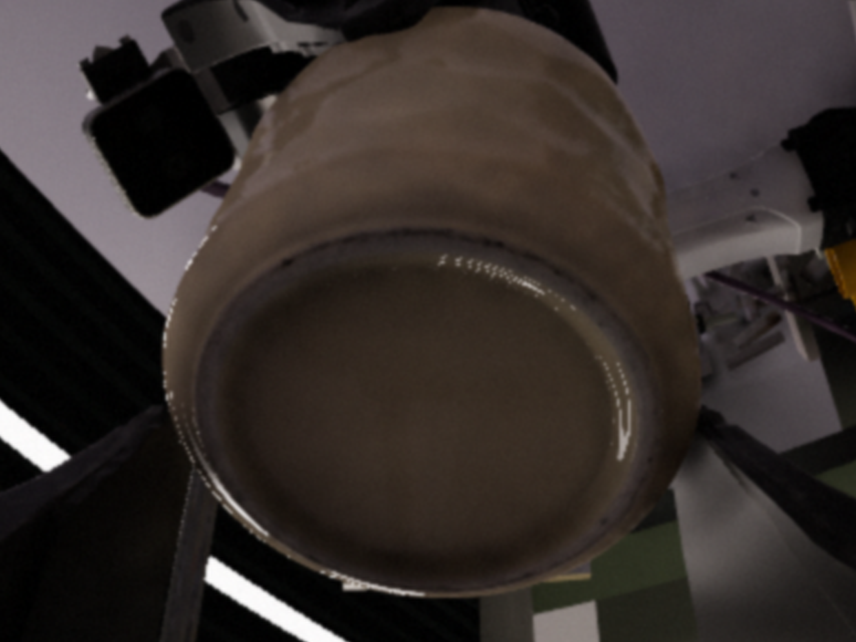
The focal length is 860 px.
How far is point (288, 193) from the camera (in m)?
0.111
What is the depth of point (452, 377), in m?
0.118
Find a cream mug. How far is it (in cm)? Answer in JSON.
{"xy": [474, 335], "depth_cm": 11.5}
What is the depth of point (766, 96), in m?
0.882
